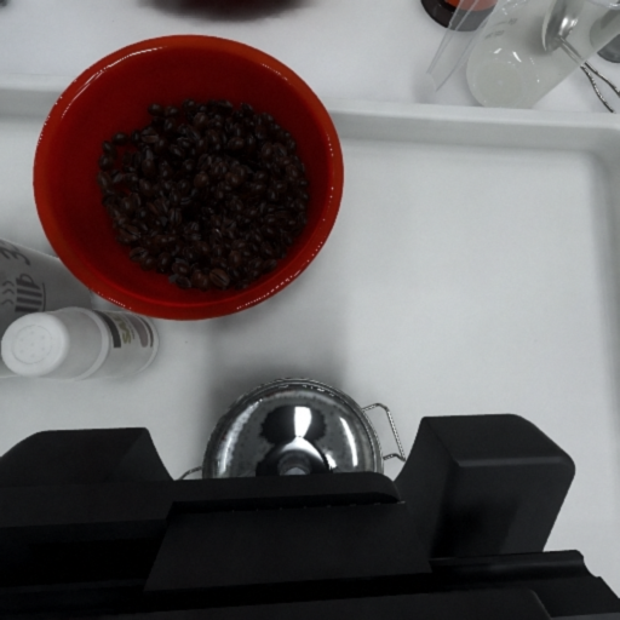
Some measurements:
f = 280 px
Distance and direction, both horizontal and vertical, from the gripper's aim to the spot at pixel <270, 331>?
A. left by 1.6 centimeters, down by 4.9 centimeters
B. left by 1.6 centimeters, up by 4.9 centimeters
B
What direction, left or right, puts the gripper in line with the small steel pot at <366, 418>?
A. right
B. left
A
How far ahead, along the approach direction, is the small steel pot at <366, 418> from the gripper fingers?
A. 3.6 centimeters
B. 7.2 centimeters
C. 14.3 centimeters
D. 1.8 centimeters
D
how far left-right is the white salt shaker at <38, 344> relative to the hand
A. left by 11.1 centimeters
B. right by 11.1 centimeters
A
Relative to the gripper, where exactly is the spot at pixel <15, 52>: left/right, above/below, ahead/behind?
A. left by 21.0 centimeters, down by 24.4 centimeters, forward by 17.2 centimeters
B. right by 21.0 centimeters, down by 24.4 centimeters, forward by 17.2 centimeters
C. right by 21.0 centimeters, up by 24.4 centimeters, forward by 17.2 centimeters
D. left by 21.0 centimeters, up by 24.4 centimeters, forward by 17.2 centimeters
D
